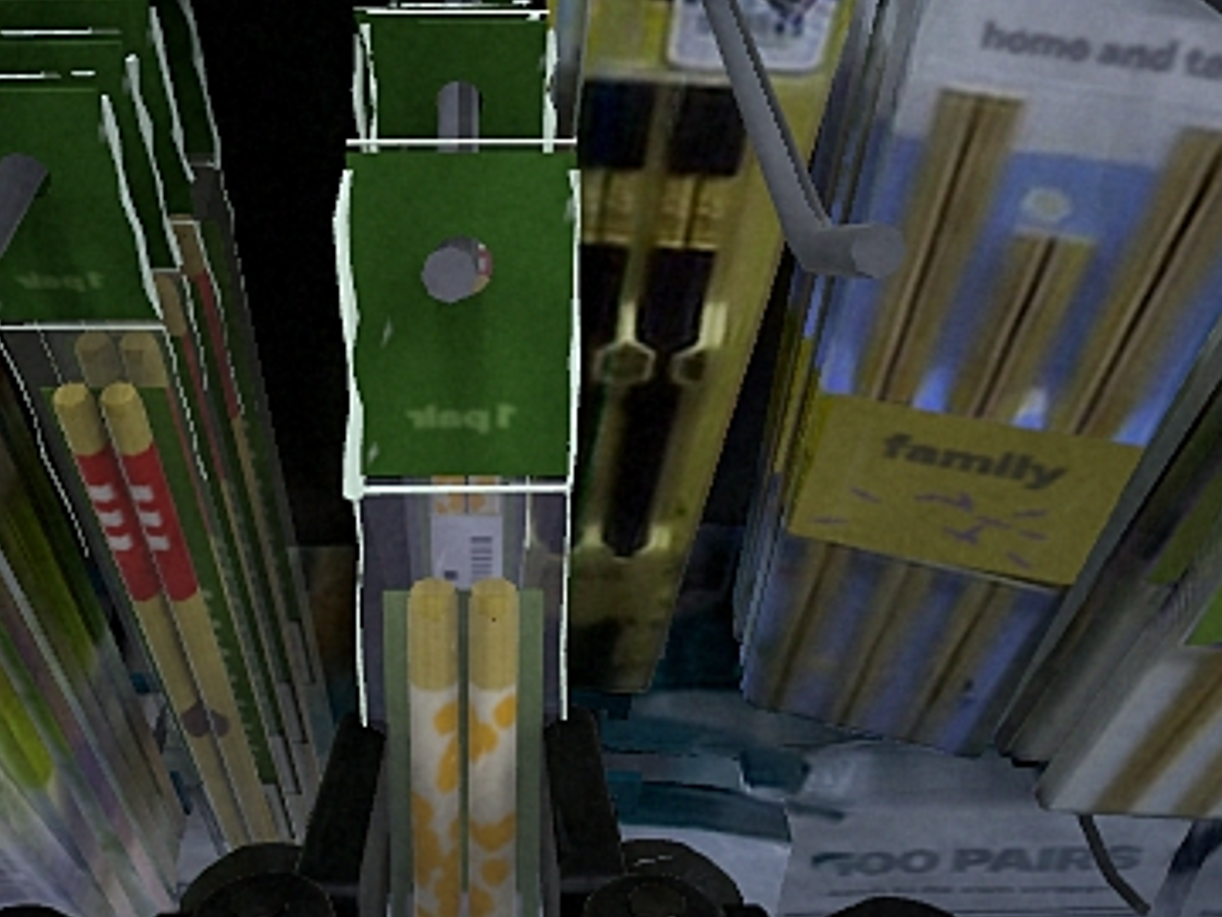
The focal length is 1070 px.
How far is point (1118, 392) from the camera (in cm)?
24.3
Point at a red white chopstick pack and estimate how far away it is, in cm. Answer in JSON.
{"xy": [232, 755], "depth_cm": 22.9}
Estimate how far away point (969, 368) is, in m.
0.25
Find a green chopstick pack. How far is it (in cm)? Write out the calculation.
Position in the image: (463, 684)
Edge pixels: (360, 558), (566, 558)
Size in pixels = 566 - 360 = 206 px
Actual size ≈ 2.4 cm
Depth = focal length · actual size / size in pixels = 1070 · 2.4 / 206 = 12.5 cm
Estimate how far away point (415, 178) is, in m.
0.11
